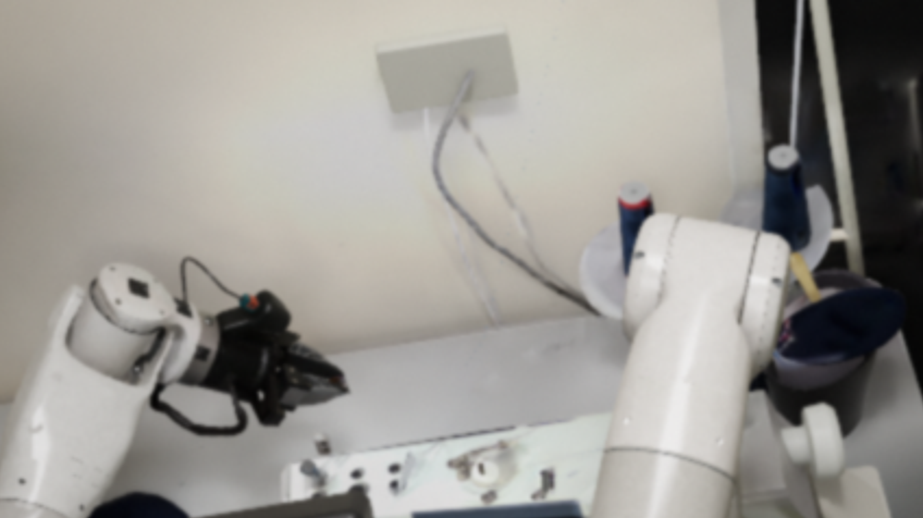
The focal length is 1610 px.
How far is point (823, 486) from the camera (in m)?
1.545
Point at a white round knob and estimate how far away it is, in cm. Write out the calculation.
Location: (817, 445)
Edges: (804, 407), (823, 480)
Size in the image = sqrt((823 - 804)^2 + (480 - 407)^2) = 75 px
True size ≈ 6.9 cm
Depth = focal length * true size / size in the image = 1610 * 6.9 / 75 = 148.1 cm
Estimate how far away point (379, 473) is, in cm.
148.6
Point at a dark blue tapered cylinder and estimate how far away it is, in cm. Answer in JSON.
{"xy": [795, 218], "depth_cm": 170.0}
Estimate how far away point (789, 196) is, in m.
1.677
